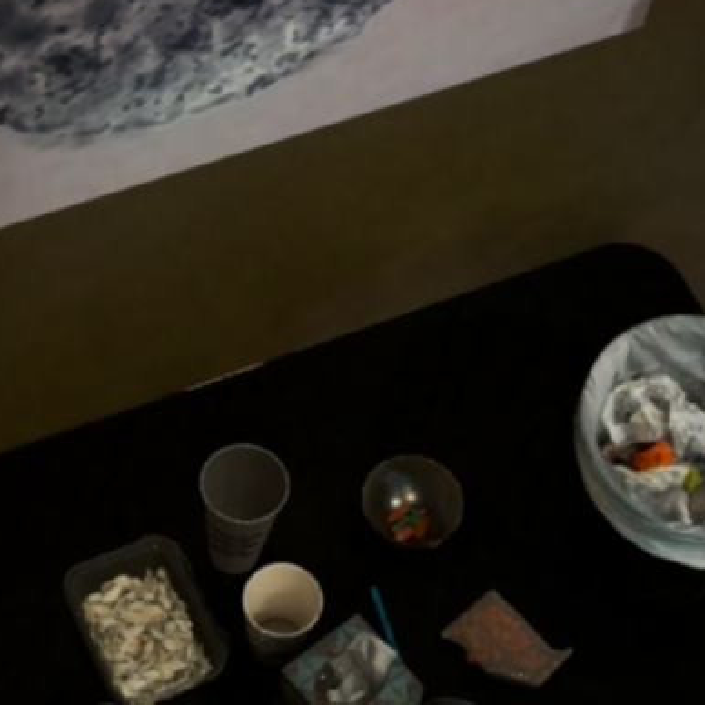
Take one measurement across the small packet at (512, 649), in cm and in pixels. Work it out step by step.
Actual size: about 12.3 cm
Edge pixels: (463, 612), (548, 677)
Size in the image = sqrt((548 - 463)^2 + (677 - 612)^2) = 107 px
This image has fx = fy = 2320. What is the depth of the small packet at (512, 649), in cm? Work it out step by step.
Depth = focal length * actual size / size in the image = 2320 * 12.3 / 107 = 266.7 cm
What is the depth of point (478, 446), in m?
2.81
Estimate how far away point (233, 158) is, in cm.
244.5
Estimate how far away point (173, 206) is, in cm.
247.0
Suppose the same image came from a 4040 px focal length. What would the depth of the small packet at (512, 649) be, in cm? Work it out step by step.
Depth = focal length * actual size / size in the image = 4040 * 12.3 / 107 = 464.4 cm
